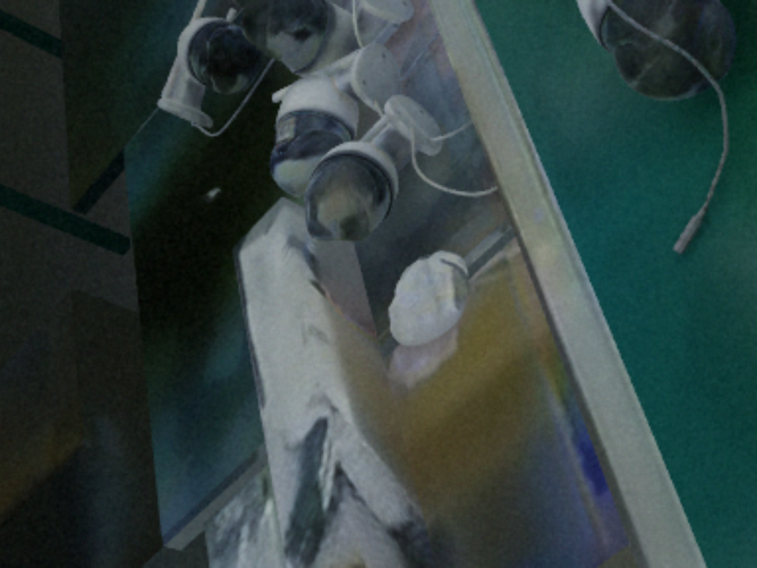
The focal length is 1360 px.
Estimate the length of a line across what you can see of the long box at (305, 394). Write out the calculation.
Real size ≈ 12.5 cm
Endpoints: (260, 406), (388, 375)
Size in pixels = √((388 - 260)² + (406 - 375)²) = 132 px
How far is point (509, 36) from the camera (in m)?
1.168
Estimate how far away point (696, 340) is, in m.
0.898
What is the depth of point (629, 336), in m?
0.943
